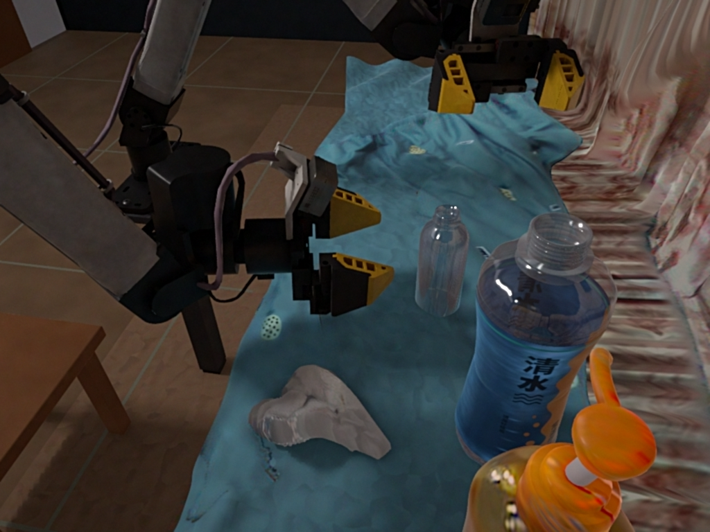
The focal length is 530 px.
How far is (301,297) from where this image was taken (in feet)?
1.702

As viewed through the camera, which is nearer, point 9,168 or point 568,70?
point 9,168

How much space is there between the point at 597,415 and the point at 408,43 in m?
0.537

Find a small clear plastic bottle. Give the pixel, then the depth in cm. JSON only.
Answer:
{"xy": [435, 264], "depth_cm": 54.8}

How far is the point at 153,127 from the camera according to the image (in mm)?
728

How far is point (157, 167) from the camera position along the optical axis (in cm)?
45.7

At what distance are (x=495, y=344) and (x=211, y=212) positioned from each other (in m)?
0.275

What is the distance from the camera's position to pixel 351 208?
578mm

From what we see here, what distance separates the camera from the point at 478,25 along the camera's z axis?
0.555 metres

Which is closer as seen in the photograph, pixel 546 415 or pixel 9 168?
pixel 9 168

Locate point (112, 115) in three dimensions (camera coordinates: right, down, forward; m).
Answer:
(-0.311, -0.194, 0.676)

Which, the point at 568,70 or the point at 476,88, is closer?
the point at 568,70

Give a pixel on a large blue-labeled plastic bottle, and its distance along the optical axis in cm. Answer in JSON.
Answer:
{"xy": [550, 309], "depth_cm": 32.2}

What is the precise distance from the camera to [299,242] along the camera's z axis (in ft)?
1.639

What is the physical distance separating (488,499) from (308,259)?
0.308 metres

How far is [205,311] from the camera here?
1.002m

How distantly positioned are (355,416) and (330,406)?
0.082 feet

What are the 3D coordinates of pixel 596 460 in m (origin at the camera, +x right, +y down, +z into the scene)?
(0.080, 0.064, 0.174)

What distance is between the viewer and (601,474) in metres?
0.177
